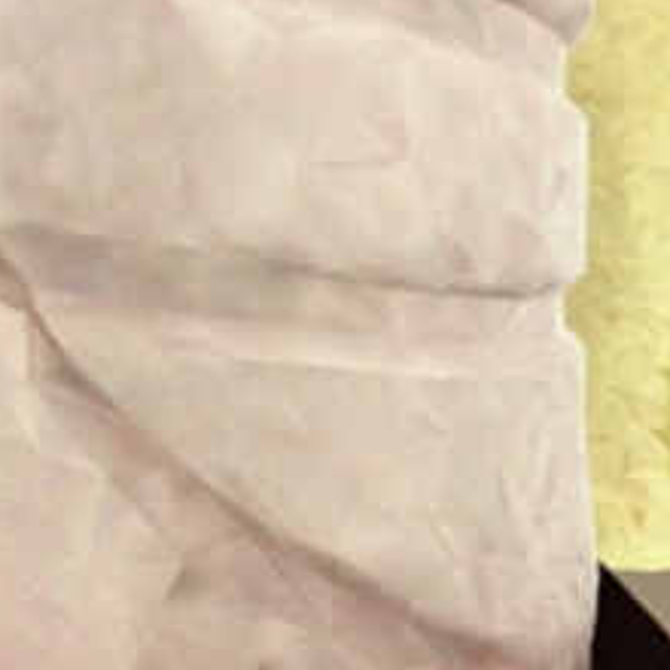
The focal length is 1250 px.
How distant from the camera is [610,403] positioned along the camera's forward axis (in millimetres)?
242

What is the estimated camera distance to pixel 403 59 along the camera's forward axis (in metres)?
0.08

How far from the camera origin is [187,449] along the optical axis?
3.43 inches

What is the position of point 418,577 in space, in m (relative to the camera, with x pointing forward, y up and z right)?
(0.091, -0.018, 0.006)

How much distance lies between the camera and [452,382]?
0.09 metres

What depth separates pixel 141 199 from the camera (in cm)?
8.0

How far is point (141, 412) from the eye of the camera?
8.7 centimetres

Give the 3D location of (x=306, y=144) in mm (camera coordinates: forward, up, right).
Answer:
(79, 12, -2)

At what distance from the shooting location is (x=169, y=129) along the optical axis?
7.8 centimetres

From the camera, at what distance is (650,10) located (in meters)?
0.23

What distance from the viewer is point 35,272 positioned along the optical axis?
8.7 cm

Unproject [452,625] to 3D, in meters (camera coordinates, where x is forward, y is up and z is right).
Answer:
(0.094, -0.022, 0.009)

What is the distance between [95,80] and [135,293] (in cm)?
1.5
